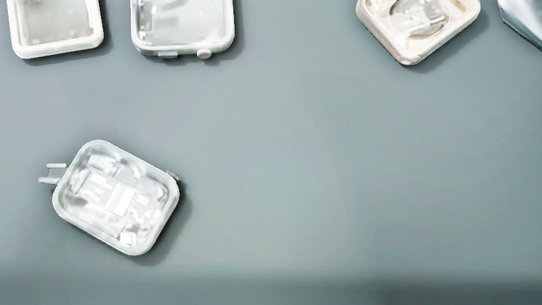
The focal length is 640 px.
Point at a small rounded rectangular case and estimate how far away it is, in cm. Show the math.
Pixel: (143, 202)
Endpoints: (61, 163), (166, 222)
Size in the image = √((166 - 61)² + (222 - 163)²) = 120 px
True size ≈ 4.9 cm
Distance = focal length · true size / size in the image = 640 · 4.9 / 120 = 26.1 cm
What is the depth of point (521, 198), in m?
0.262
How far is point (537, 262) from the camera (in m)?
0.256
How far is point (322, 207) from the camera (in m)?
0.261
